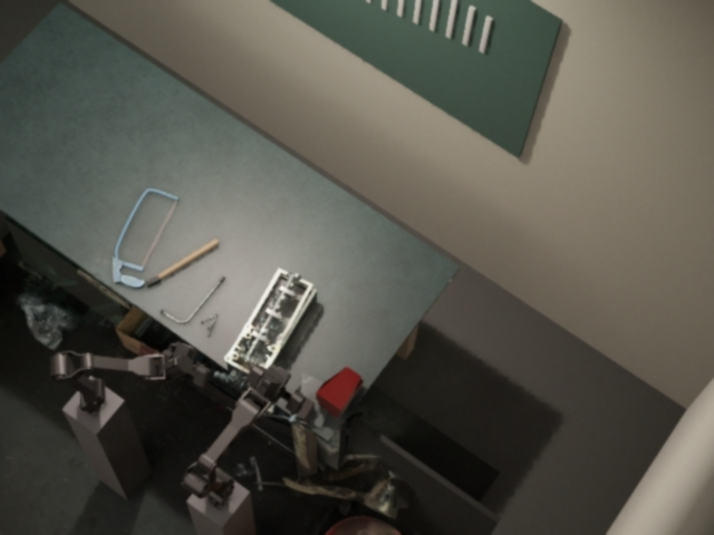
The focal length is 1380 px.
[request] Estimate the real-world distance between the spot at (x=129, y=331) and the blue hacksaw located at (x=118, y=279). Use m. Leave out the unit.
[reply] 0.61
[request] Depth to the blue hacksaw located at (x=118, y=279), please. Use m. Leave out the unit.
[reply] 4.52
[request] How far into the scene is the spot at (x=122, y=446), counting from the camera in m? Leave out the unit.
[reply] 4.65
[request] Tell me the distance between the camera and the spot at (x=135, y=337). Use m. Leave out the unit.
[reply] 5.12
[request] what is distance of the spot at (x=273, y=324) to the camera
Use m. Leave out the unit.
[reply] 4.42
